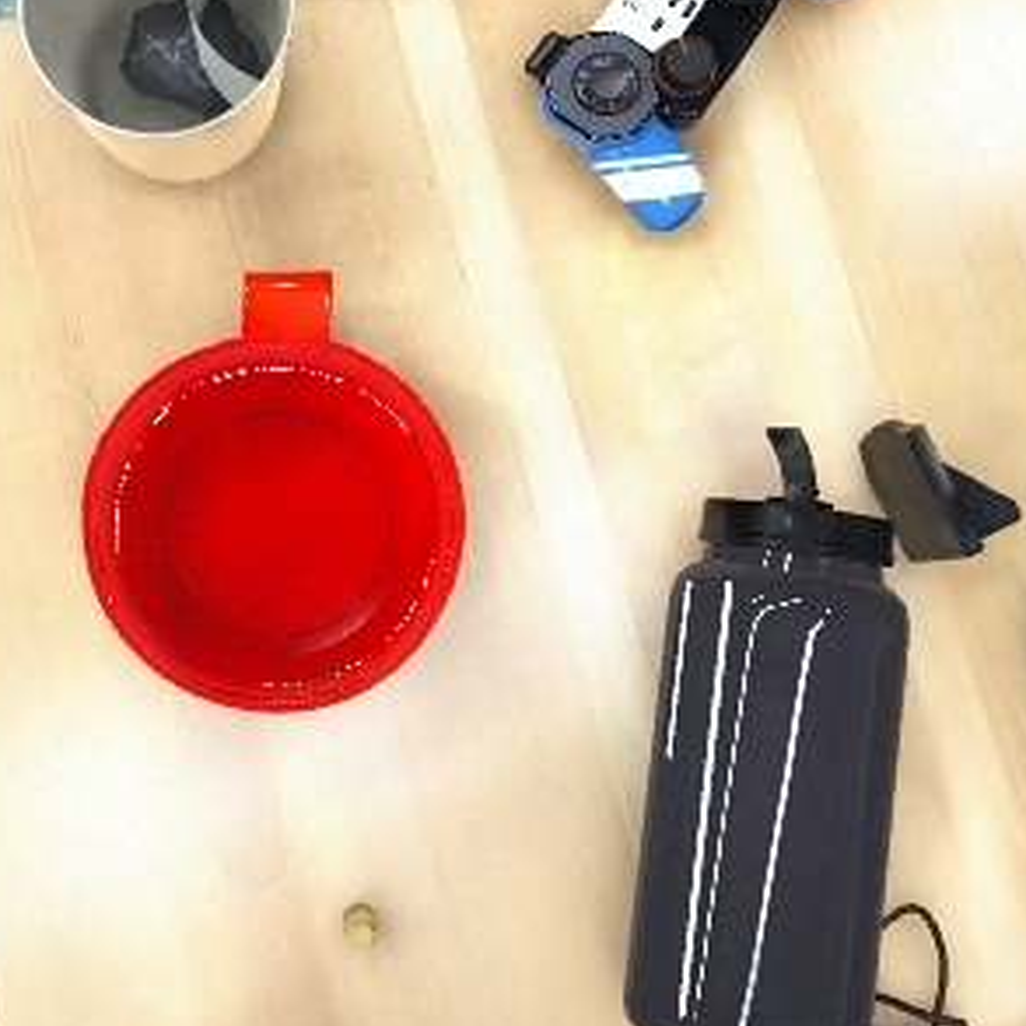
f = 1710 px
Quick check: width of the red container at x=250, y=555 (mm)?

140

What's the distance from my viewpoint to the small black block (mm)?

642

What's the z-distance of the red container at x=250, y=555 from the camera (mm)?

654

